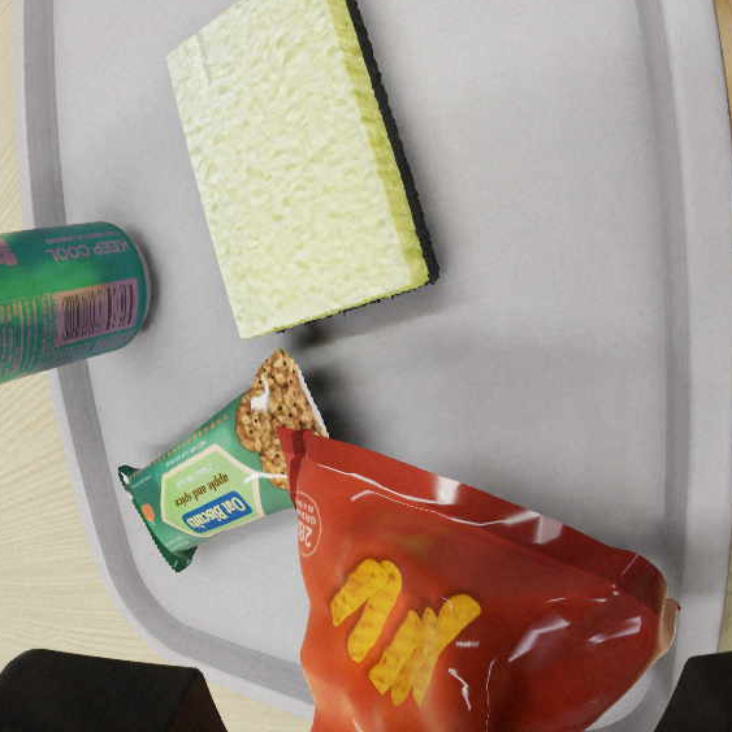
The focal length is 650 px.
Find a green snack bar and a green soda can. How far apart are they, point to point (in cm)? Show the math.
Green snack bar: pixel (237, 473), depth ~ 22.4 cm
Green soda can: pixel (102, 300), depth ~ 22.7 cm
Offset in the image plane ~ 8.6 cm
Depth offset = 22.7 - 22.4 = 0.3 cm
Distance = sqrt(offset in the image plane**2 + depth offset**2) = sqrt(8.6**2 + 0.3**2) = 8.6 cm
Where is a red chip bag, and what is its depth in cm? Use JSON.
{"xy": [545, 616], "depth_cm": 12.2}
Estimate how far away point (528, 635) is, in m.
0.121
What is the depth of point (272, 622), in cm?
27.8
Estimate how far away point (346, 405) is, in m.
0.224
